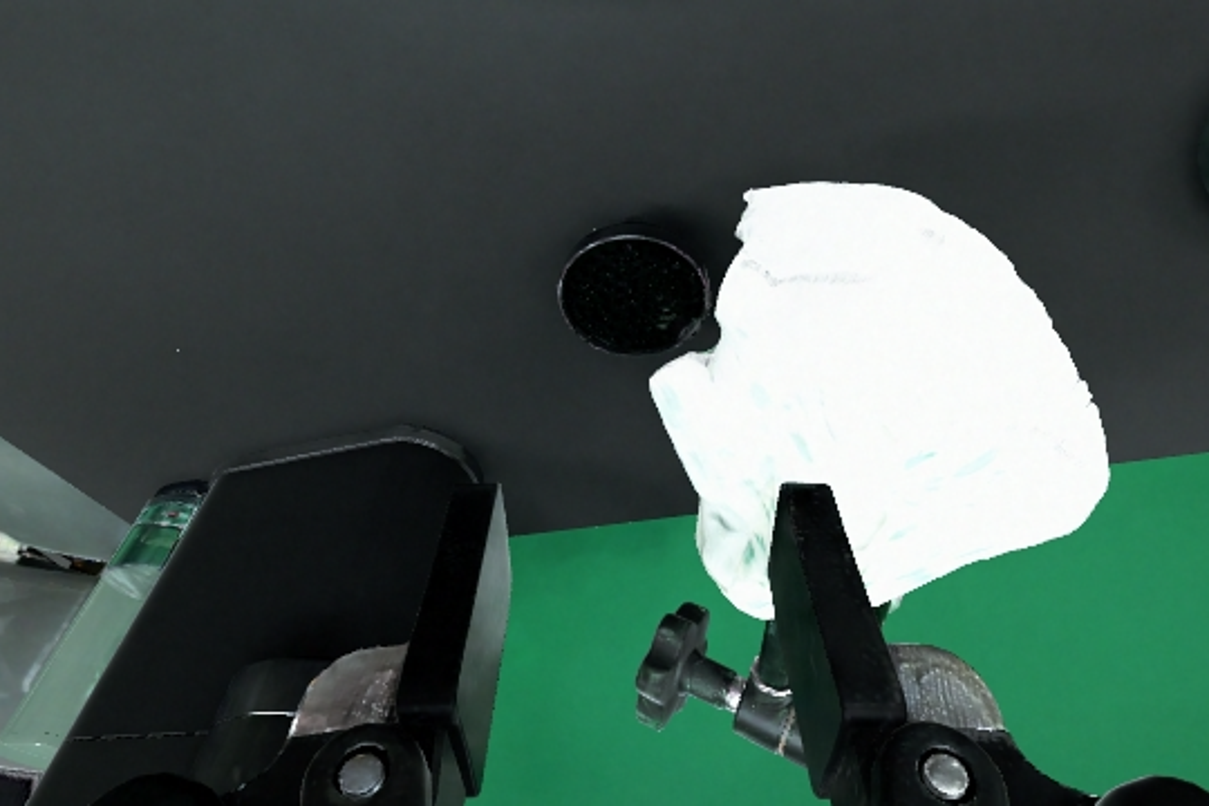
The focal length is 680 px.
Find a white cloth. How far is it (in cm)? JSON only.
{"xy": [921, 419], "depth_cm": 21.8}
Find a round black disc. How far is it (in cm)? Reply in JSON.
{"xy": [621, 314], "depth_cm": 40.9}
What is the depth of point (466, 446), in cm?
56.9
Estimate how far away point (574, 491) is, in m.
0.605
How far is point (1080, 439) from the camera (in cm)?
25.1
